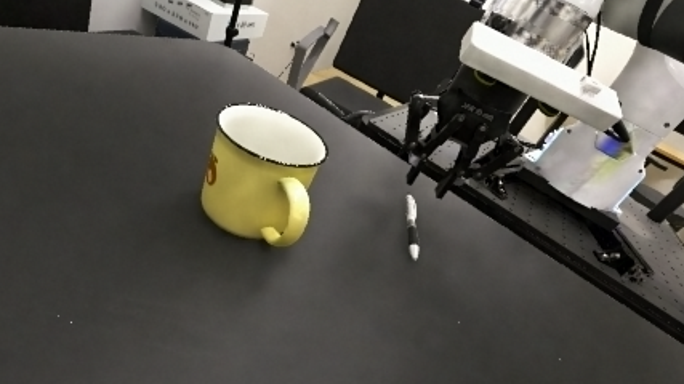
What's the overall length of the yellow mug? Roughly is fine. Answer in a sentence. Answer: The span of the yellow mug along its longest direction is 12 centimeters.
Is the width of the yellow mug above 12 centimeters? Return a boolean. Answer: False
